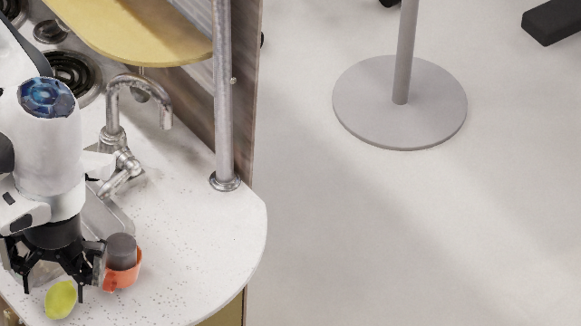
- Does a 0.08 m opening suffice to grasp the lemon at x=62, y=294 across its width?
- Yes.
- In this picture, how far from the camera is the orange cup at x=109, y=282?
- 2.48 m, roughly.
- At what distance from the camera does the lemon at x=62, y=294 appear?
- Around 2.46 m.
